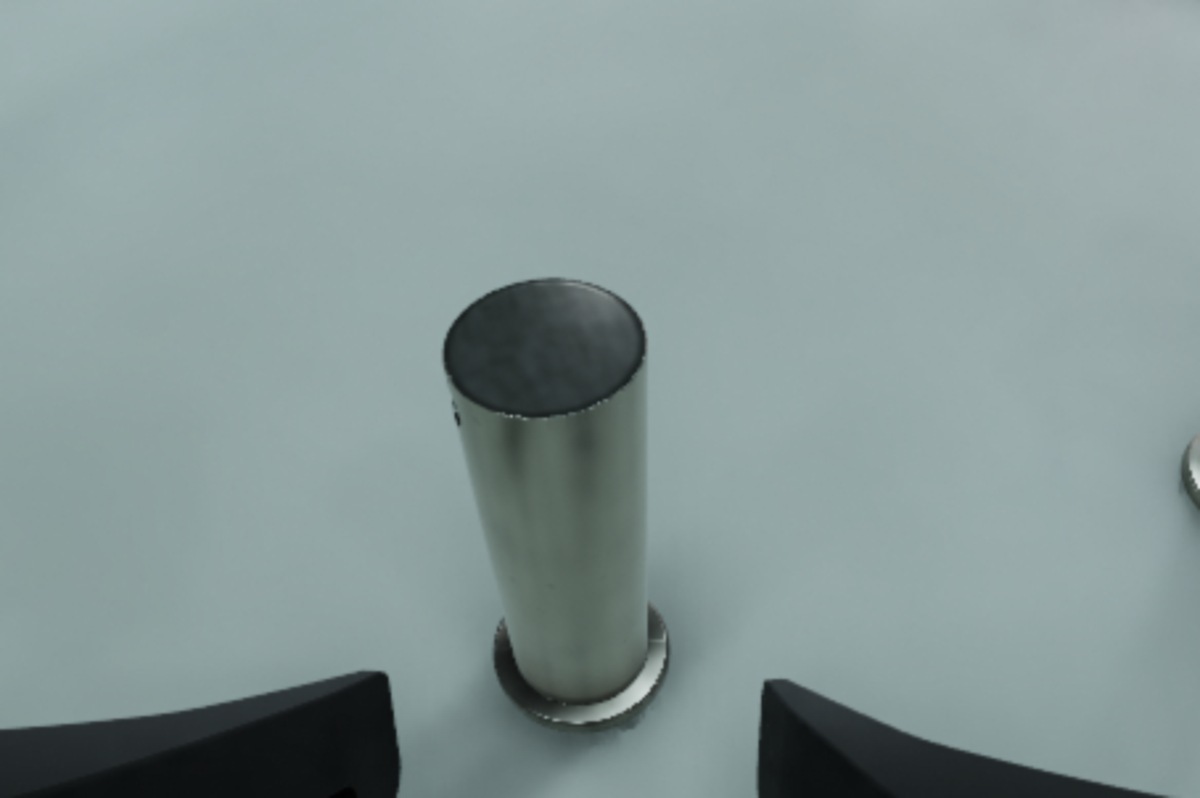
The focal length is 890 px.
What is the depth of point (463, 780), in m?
0.11
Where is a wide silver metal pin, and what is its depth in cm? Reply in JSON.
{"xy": [553, 434], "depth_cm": 7.8}
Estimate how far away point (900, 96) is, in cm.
26.3
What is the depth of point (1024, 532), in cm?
14.3
